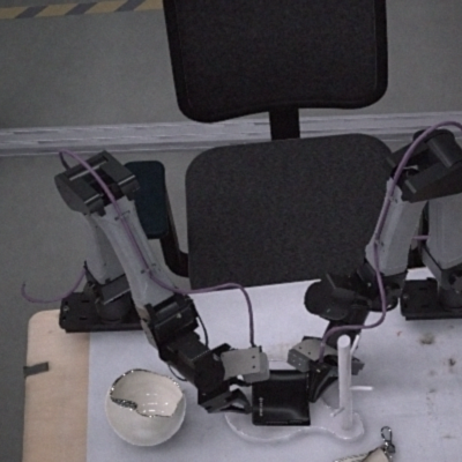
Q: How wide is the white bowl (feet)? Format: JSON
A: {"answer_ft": 0.4}
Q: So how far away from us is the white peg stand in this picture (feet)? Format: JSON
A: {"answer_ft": 7.4}
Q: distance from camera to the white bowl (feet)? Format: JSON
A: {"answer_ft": 7.5}
